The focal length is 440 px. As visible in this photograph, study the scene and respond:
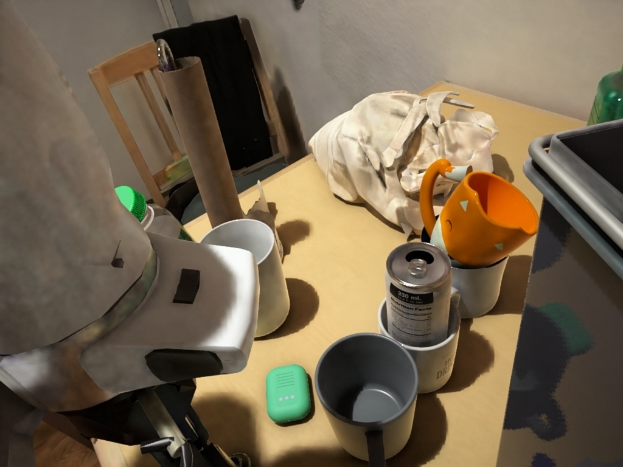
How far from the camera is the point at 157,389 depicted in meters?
0.234

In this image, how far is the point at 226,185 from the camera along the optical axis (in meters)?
0.533

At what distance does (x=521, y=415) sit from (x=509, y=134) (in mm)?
668

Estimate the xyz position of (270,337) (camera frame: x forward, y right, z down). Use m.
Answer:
(0.529, -0.050, 0.126)

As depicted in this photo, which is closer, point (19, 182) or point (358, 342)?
point (19, 182)

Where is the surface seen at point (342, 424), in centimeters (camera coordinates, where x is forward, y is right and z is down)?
(35.7, 2.6, 15.6)

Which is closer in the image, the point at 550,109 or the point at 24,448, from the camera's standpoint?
the point at 24,448

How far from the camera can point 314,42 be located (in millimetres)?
1305

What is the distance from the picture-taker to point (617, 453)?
0.136m

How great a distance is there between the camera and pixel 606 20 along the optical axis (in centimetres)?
68.6

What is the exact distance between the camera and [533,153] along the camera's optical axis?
133 mm

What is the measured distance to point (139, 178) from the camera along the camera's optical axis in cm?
207.0

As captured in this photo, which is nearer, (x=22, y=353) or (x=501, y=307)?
(x=22, y=353)

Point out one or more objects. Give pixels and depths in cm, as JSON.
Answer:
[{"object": "cardboard tube", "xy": [204, 124], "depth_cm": 47.6}, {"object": "orange mug", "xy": [497, 231], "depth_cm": 40.5}, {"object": "grey cup", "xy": [375, 393], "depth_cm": 45.1}, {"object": "cream cloth bag", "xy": [393, 134], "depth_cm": 62.1}]

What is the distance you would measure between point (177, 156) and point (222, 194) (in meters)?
0.840

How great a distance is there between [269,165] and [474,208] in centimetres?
109.4

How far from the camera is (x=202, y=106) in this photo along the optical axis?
465 mm

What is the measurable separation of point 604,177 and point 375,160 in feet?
1.443
